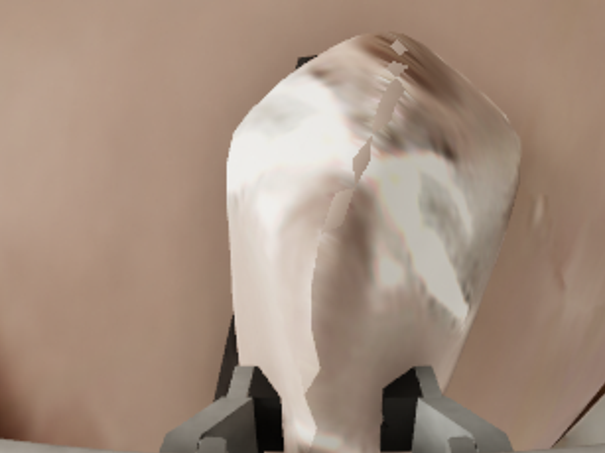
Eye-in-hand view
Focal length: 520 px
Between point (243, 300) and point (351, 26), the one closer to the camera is point (243, 300).
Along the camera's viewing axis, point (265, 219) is 11.7 cm out.
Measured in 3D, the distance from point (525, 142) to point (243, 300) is 14.5 cm.
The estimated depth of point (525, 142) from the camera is 21.1 cm.
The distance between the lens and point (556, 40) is 20.5 cm.
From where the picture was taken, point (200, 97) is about 15.6 cm away.
